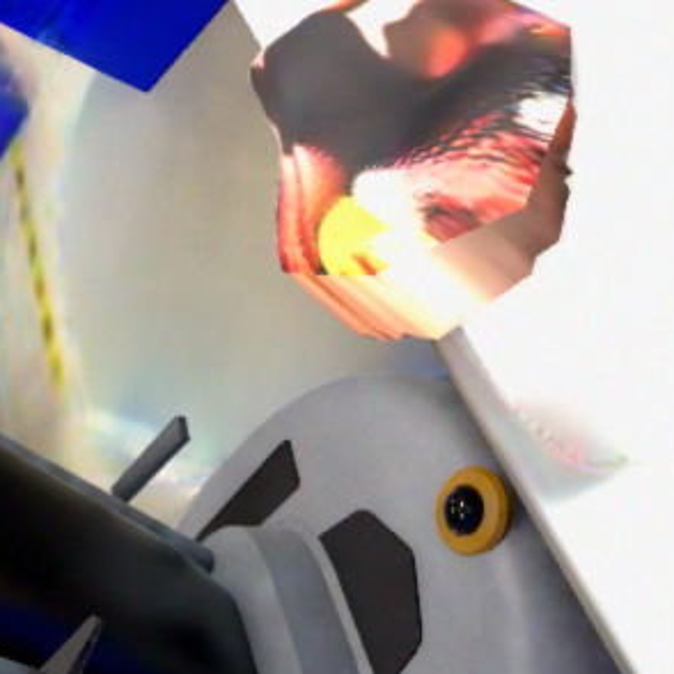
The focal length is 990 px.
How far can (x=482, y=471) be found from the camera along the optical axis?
827 millimetres

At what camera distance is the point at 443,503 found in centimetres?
83.1

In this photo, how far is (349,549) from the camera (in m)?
0.909

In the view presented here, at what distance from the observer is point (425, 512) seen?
0.861 meters

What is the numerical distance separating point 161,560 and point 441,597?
0.742ft

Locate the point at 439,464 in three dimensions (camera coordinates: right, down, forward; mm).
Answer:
(87, 107, 866)

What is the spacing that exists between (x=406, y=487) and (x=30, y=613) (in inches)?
14.36

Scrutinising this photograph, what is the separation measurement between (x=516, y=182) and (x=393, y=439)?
1.511ft

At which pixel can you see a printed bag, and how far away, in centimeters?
(383, 145), 54.4 centimeters

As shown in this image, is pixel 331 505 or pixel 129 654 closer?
pixel 129 654

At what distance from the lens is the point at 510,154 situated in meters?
0.488

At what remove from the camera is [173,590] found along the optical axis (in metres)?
0.767

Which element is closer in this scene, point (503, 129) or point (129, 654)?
point (503, 129)

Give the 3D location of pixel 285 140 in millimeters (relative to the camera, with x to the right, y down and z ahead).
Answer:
(-32, -121, 601)

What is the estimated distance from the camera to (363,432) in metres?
0.941

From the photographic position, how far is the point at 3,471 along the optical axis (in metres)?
0.648
